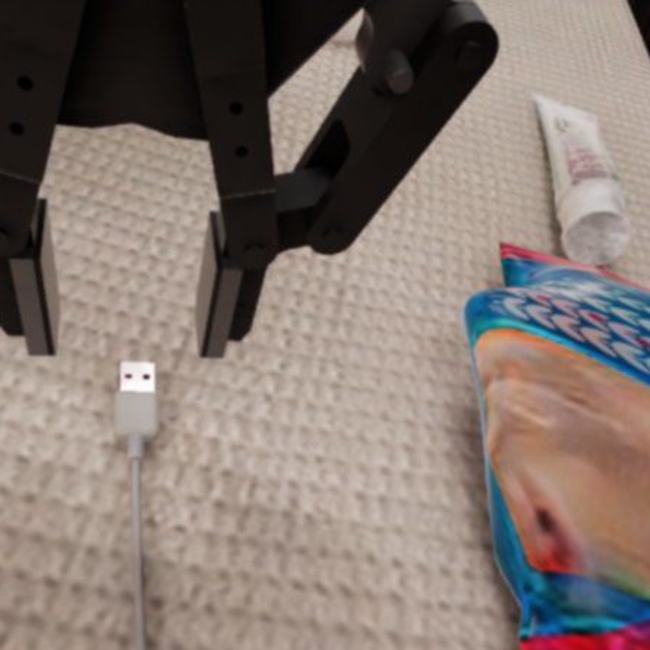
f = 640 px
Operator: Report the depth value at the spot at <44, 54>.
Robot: 10.8 cm
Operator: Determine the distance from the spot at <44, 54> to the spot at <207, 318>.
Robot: 7.7 cm
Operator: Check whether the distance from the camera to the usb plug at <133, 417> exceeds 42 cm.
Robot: no
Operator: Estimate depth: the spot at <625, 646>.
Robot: 17.5 cm
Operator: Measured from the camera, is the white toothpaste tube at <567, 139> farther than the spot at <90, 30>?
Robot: yes
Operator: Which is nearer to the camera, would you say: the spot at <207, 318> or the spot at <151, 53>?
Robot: the spot at <151, 53>
